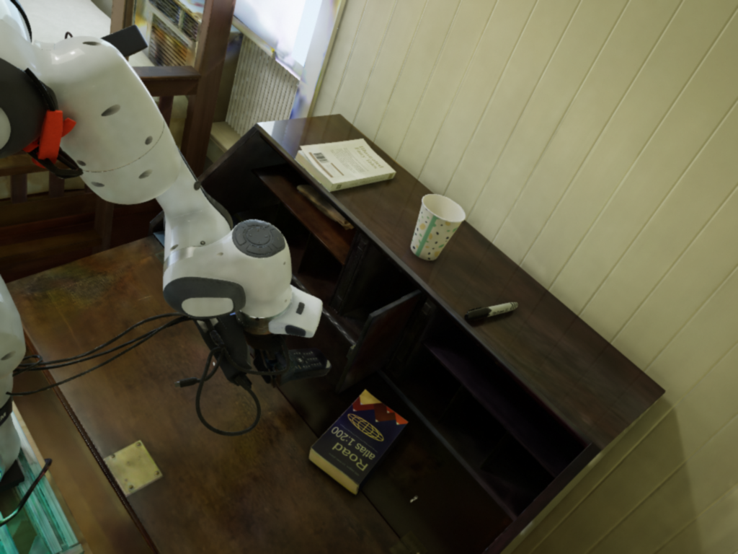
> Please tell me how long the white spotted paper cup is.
0.13 meters
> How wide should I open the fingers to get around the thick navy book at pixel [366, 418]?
0.11 meters
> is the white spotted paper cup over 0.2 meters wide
No
